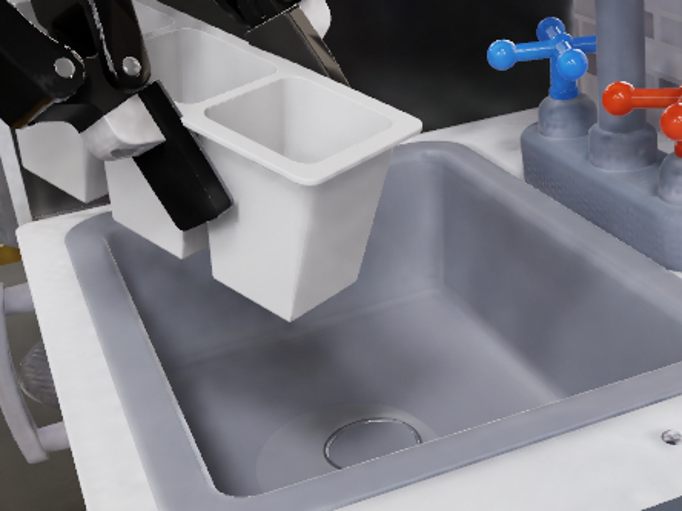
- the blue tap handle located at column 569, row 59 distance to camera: 439 mm
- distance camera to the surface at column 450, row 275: 542 mm
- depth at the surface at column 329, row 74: 343 mm
